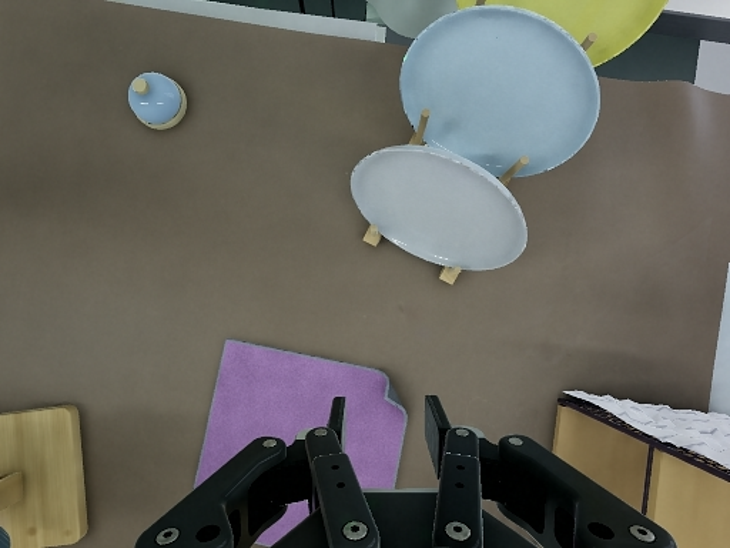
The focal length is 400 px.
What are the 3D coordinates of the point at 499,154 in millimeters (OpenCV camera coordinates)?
(149, -132, 441)

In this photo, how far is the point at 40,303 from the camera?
0.515 m

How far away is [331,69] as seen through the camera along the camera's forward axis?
0.517 metres

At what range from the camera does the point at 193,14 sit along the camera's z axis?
52.6 centimetres

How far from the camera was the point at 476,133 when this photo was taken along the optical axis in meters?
0.430

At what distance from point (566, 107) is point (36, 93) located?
0.645 metres

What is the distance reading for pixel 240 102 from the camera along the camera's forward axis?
0.519 m

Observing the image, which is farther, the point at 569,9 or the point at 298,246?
the point at 298,246

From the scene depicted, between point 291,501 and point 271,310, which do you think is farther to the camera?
point 271,310

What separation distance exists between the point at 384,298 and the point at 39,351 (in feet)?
1.470

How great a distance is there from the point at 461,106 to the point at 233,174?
292mm

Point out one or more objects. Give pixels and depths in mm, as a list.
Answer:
- white plate (414, 184): 394 mm

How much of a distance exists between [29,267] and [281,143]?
36.5 centimetres

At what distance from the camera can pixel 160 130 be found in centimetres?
52.1

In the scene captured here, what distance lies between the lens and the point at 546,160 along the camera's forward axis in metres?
0.411

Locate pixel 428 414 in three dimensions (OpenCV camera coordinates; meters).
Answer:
(0.030, 0.066, 0.187)

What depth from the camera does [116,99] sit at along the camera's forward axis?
0.524 m

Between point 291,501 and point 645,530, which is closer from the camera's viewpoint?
point 645,530
